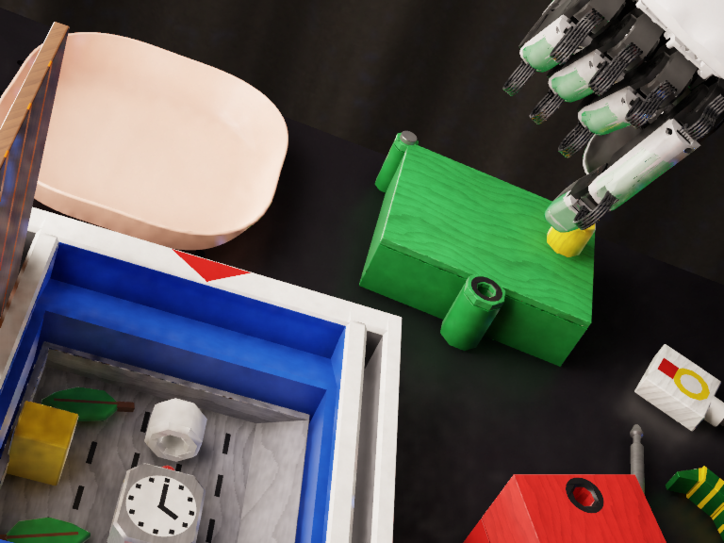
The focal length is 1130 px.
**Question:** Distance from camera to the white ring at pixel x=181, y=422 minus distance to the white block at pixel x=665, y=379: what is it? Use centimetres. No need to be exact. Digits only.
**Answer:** -15

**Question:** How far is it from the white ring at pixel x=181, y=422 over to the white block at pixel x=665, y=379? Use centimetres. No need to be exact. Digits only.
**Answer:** 26

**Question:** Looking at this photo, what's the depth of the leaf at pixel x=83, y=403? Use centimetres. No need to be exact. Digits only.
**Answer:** 42

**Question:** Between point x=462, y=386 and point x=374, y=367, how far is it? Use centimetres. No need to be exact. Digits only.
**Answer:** 8

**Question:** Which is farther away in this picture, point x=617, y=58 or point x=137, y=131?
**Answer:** point x=137, y=131

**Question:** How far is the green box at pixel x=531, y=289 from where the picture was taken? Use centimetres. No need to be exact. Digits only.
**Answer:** 54

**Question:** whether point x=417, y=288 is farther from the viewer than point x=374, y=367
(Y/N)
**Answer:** Y

